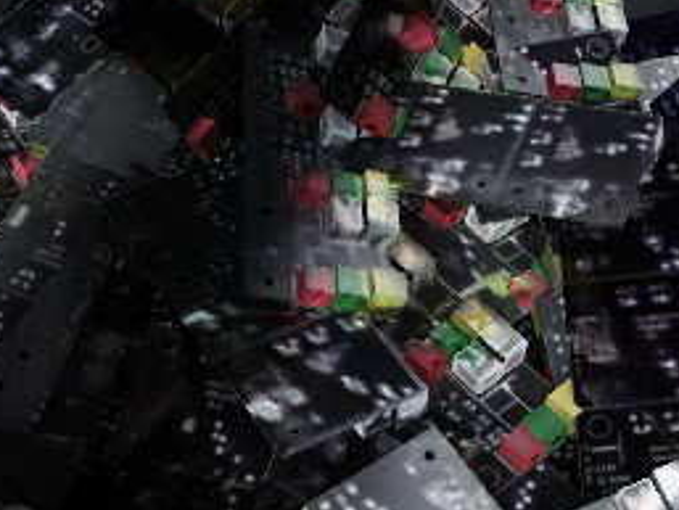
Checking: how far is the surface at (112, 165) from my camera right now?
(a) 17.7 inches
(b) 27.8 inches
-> (a)
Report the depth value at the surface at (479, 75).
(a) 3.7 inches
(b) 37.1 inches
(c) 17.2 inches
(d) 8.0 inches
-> (c)
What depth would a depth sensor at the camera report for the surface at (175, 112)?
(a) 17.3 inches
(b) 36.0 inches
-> (a)
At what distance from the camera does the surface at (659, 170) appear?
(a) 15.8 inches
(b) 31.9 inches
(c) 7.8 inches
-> (a)
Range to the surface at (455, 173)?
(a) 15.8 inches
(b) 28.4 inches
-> (a)
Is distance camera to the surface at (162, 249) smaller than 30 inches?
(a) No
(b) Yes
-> (b)
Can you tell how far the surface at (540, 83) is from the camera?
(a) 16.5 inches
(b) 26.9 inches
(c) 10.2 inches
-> (a)
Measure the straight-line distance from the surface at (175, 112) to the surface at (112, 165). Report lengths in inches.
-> 1.0 inches
